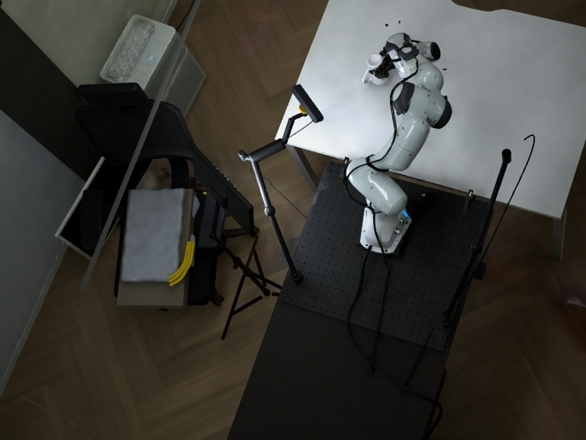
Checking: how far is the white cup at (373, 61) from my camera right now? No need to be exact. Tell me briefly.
From the lens, the white cup at (373, 61) is about 4.3m away.
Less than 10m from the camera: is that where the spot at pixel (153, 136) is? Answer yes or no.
yes
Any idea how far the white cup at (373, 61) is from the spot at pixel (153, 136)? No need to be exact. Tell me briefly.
Going straight from the white cup at (373, 61) to the spot at pixel (153, 136) covers 1.0m.
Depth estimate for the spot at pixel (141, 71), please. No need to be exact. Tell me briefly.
The z-distance from the camera to the spot at pixel (141, 71) is 5.0m.
